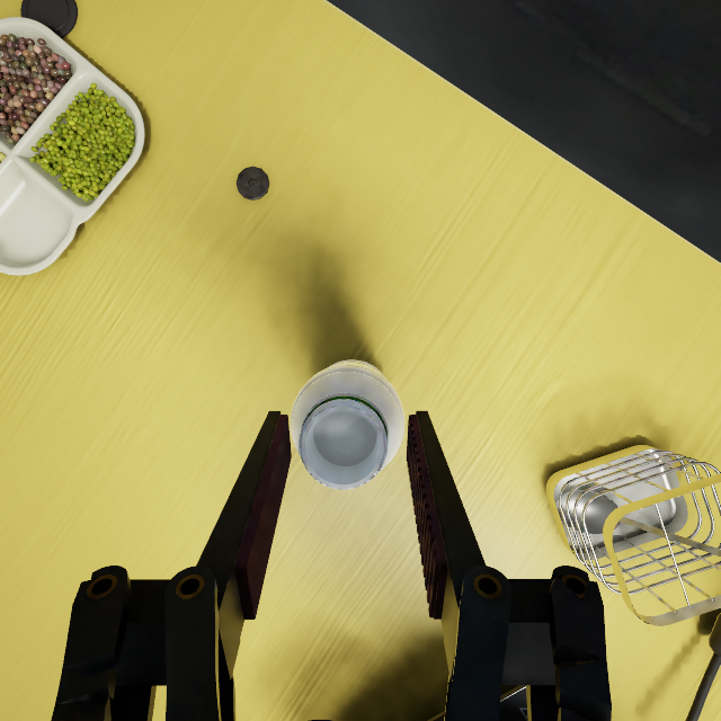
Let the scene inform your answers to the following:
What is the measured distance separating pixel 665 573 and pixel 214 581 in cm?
40.6

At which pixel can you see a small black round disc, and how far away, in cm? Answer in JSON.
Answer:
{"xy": [258, 181], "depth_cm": 35.3}

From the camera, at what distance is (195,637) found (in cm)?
8.7

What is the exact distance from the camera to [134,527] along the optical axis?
359 millimetres

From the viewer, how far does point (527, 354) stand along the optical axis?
1.171 feet

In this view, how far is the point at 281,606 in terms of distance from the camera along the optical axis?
1.180 ft

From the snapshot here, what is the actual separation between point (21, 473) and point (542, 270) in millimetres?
458

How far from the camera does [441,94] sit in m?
0.355

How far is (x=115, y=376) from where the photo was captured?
1.173ft

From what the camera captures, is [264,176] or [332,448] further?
[264,176]

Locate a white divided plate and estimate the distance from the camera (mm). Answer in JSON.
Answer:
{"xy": [41, 212], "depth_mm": 352}

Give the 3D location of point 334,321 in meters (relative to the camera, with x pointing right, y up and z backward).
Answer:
(-0.022, 0.032, -0.357)

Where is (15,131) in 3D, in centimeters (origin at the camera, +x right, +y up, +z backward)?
(-27.2, 18.1, -34.4)

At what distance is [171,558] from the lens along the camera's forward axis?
35.9 cm

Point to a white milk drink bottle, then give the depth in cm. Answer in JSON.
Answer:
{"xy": [329, 428], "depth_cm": 19.5}

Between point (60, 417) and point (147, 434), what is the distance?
73 millimetres

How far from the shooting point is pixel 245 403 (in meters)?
0.358

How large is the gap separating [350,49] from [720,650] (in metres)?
0.556

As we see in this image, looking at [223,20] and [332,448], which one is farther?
[223,20]

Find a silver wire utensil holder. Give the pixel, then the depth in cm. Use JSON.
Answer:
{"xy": [649, 499], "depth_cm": 26.4}

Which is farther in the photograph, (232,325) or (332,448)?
(232,325)
